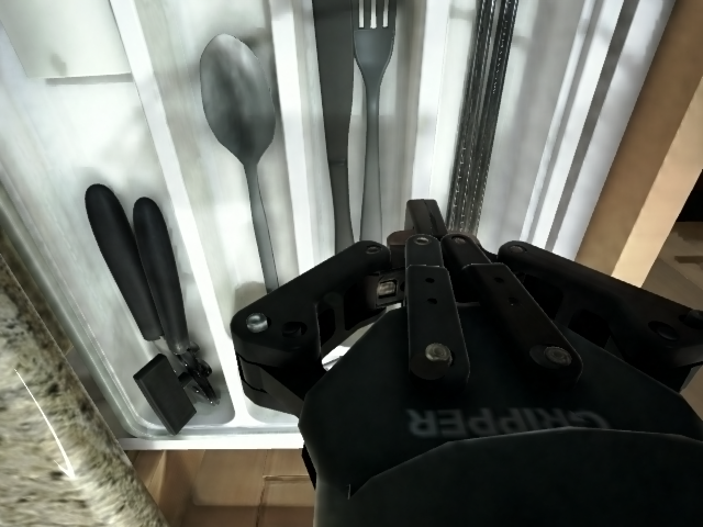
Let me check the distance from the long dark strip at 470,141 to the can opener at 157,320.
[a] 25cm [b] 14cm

a

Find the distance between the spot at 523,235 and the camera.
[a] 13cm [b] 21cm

b

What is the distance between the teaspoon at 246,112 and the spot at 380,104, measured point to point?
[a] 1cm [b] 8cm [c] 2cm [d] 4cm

b

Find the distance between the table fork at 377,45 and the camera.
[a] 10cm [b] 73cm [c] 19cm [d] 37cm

c

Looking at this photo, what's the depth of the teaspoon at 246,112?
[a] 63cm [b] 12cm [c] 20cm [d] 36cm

c

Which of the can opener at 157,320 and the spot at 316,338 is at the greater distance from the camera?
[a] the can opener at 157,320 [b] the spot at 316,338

a

